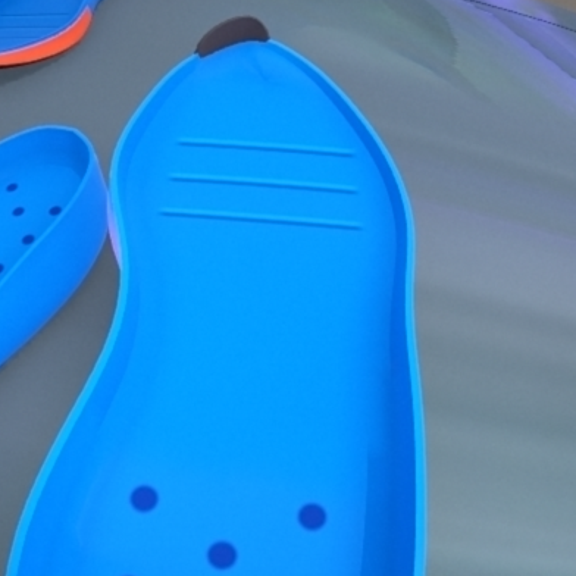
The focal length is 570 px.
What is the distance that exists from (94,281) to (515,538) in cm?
20.0

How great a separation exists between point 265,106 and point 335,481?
0.133 meters

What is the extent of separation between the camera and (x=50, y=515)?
9.0cm

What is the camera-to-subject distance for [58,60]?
34.3 cm

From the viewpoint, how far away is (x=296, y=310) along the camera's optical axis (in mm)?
139

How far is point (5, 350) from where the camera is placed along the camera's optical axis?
20.1cm

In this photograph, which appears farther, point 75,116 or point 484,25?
point 484,25

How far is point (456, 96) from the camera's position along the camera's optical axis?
349mm

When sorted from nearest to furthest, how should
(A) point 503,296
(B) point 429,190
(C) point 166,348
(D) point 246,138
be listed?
(C) point 166,348, (D) point 246,138, (A) point 503,296, (B) point 429,190

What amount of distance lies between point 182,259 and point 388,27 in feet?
1.092

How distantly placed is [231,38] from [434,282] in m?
0.136

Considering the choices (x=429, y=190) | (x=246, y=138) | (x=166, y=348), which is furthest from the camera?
(x=429, y=190)

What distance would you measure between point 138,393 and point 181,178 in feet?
0.259

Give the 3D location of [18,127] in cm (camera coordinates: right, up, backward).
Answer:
(-15.5, 9.5, -29.9)

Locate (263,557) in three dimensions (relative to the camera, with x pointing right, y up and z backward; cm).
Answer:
(-0.4, -4.9, -9.7)

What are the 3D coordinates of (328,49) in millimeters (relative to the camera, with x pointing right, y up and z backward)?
(30, 163, -370)

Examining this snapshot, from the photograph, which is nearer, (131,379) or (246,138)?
(131,379)

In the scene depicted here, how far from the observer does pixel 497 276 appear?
0.852ft

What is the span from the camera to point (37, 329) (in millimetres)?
215

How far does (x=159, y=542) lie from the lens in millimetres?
97

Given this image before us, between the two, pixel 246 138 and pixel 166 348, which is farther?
pixel 246 138

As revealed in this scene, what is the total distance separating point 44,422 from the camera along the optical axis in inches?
7.75
